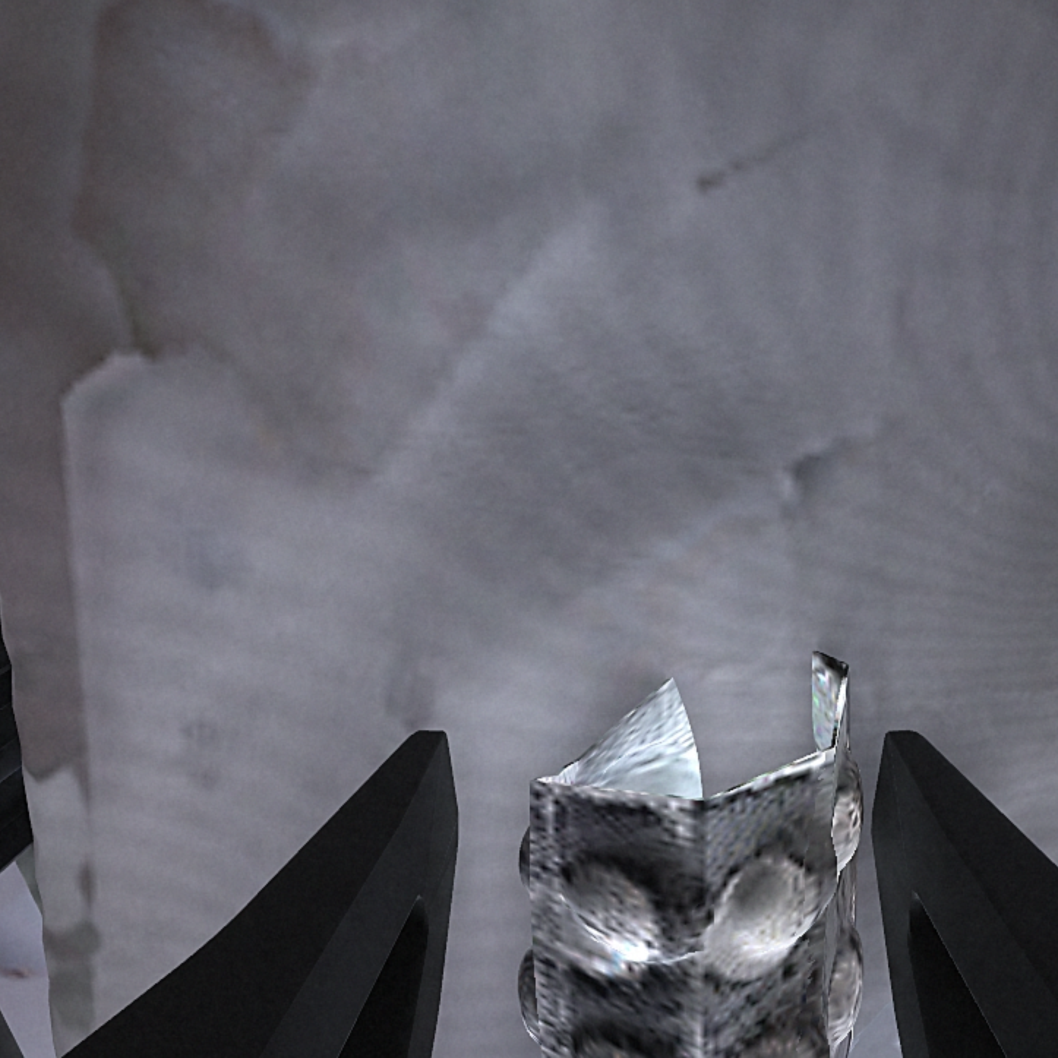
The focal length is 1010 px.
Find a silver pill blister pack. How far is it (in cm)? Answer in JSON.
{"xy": [728, 883], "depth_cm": 8.5}
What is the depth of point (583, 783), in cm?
10.7
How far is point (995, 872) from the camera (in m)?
0.071
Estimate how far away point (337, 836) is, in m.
0.076
